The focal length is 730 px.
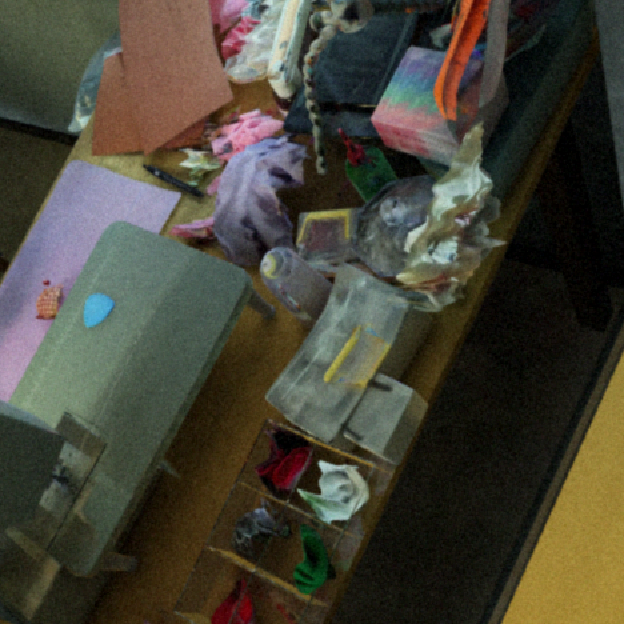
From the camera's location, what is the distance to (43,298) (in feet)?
3.440

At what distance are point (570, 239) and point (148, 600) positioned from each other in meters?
0.818

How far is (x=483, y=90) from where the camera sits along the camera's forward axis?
698 millimetres

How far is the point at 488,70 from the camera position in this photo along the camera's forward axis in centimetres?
69.1

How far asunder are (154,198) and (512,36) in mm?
552

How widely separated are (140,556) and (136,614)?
0.066 meters

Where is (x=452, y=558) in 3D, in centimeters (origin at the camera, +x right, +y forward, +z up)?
(28.1, 143.3, -49.1)

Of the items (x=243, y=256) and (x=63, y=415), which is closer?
(x=63, y=415)

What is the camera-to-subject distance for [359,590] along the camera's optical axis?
58.55 inches

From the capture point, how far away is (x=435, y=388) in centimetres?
78.9

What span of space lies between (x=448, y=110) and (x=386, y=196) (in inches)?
5.75

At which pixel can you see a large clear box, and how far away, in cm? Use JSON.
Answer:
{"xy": [331, 350], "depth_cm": 80.1}

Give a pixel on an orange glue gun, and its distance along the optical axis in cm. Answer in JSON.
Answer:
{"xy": [475, 10], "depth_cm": 69.9}

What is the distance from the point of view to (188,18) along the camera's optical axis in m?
1.095

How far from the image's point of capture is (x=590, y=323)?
4.812ft

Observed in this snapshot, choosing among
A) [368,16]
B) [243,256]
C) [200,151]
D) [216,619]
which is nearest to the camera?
[216,619]

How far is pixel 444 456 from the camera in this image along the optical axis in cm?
152.3

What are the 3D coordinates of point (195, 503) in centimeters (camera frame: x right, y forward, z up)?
(-14.0, 86.0, -22.9)

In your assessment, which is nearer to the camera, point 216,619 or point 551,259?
point 216,619

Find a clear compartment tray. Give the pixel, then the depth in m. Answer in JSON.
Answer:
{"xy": [230, 514], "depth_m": 0.793}

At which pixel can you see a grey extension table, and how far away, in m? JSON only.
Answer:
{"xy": [211, 291], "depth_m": 0.856}
